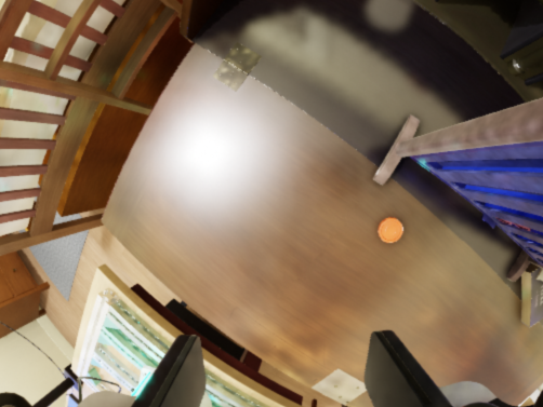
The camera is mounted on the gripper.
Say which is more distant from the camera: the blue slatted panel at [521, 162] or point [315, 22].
Point [315, 22].
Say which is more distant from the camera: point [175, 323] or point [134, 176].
Point [175, 323].
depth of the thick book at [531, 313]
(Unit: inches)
Depth: 9.7 inches.
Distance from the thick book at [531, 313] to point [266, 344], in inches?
I get 16.7 inches.
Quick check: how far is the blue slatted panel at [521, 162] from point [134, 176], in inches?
Just about 17.3 inches.
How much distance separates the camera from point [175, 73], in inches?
Roughly 12.8 inches from the viewpoint.
